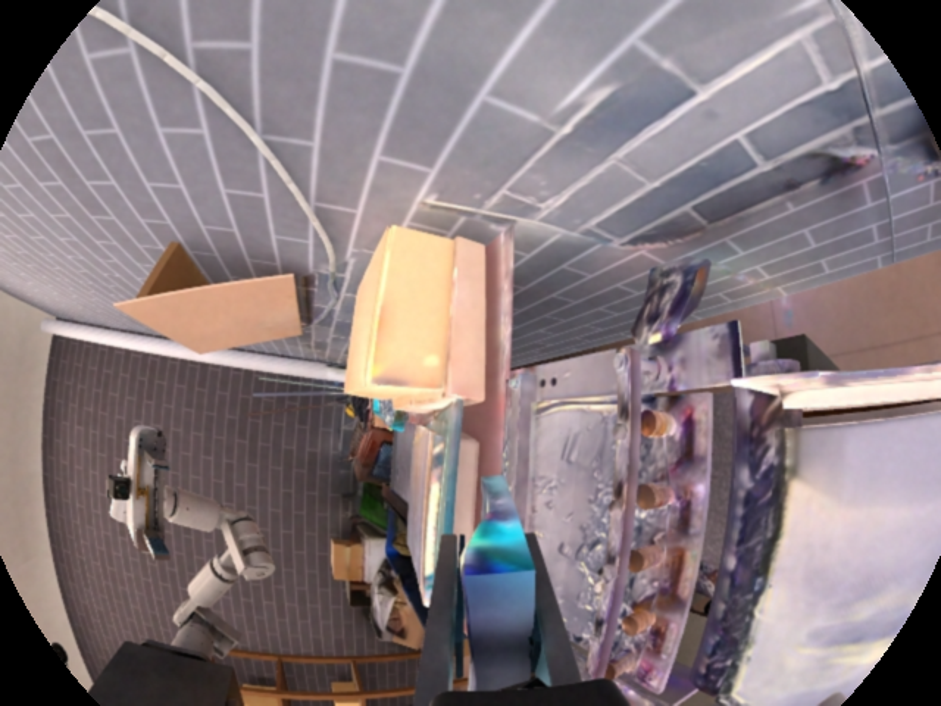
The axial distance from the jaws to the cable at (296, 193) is 0.26 metres.
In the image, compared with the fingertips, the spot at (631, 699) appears lower.
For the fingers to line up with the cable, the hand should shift 0.21 metres to the left.
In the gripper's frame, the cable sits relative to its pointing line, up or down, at 0.24 metres up.
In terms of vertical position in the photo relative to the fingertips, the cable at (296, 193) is further up.
